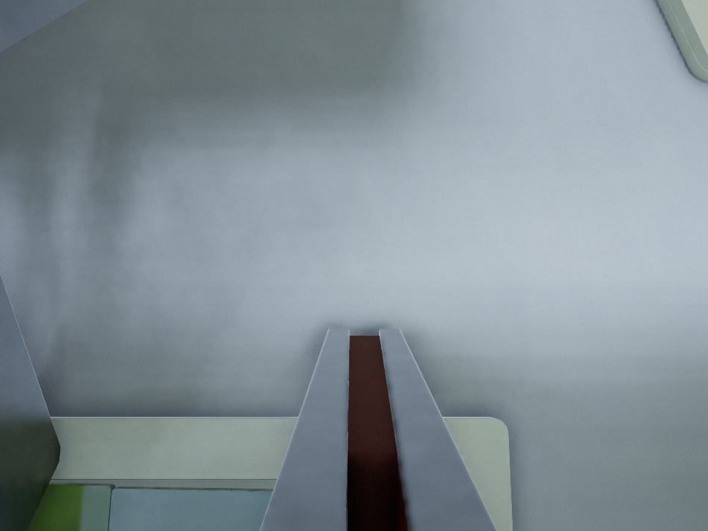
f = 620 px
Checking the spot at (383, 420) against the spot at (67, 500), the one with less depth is the spot at (383, 420).
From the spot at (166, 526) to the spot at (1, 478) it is 2.7 centimeters.
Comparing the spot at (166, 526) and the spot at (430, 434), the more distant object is the spot at (166, 526).
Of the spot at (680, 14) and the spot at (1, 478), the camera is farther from the spot at (680, 14).
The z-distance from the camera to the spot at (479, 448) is 10.4 centimeters.
